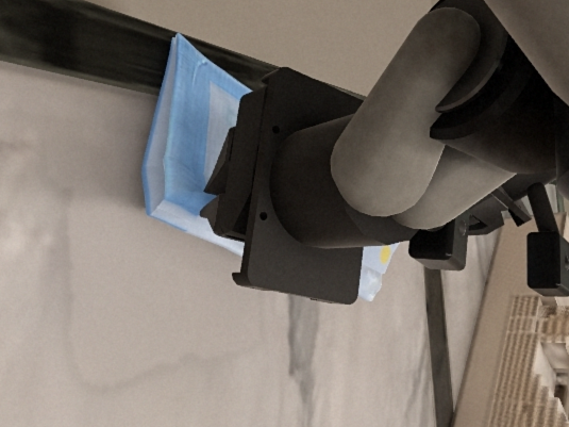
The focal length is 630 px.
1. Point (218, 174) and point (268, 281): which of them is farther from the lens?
point (218, 174)
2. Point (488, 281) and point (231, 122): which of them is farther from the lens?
point (488, 281)
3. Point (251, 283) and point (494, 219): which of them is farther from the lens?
point (494, 219)
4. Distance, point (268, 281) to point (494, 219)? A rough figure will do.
roughly 12 in
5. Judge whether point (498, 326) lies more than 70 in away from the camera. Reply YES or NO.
NO
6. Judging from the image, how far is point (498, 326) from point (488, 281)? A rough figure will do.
roughly 3 in
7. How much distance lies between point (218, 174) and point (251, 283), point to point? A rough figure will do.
roughly 3 in
